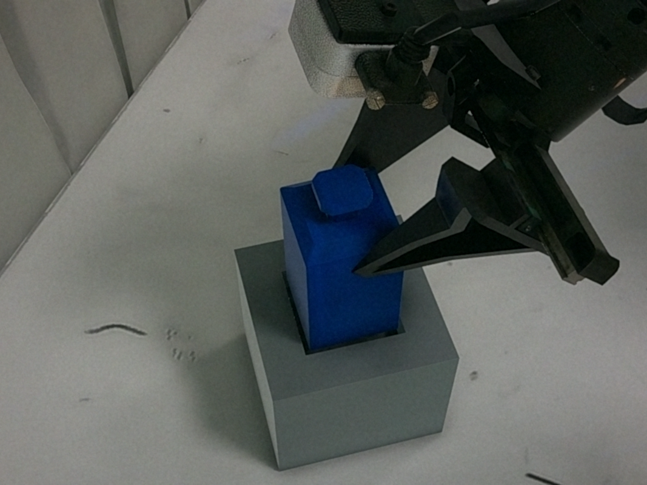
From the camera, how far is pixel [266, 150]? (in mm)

617

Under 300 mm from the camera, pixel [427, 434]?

no

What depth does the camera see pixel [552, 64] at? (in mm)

323

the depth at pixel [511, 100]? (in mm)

321

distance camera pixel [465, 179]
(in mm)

324

